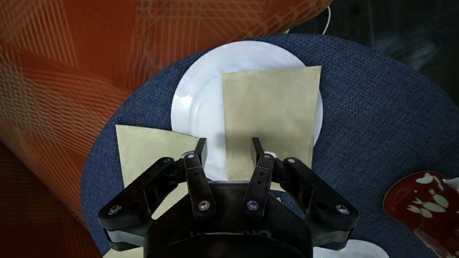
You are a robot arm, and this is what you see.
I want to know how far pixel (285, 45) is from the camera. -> Pixel (285, 45) lies at roughly 17.1 centimetres from the camera.
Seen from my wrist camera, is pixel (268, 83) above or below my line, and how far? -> Viewed through the wrist-mounted camera, pixel (268, 83) is displaced vertically from the gripper's boresight by 6.8 centimetres up.
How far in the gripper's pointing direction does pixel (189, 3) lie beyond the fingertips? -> The approach depth from the fingertips to pixel (189, 3) is about 31.0 centimetres.
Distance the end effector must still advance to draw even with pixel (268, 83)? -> The axial distance from the jaws to pixel (268, 83) is 1.0 centimetres.
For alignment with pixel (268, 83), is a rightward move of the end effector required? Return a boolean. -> True
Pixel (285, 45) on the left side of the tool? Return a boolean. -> False
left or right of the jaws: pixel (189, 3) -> From the hand's current position, pixel (189, 3) is to the left.
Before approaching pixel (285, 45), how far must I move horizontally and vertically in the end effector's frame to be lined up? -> To line the gripper up with pixel (285, 45) in its own frame, it should move 6.2 centimetres right and 10.5 centimetres up.
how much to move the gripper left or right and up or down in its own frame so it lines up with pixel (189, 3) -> The sideways and vertical offset from the gripper's axis to pixel (189, 3) is 9.9 centimetres left and 22.6 centimetres up.
